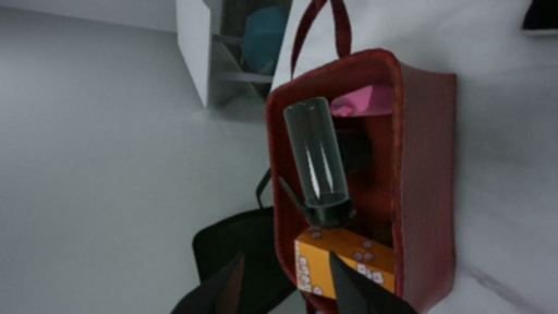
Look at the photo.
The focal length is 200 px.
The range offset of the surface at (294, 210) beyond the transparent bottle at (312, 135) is 12.9 centimeters.
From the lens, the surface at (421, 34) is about 30.5 centimeters away.
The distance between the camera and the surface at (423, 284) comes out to 25.8 centimeters.
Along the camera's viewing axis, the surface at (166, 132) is 151.7 centimeters out.
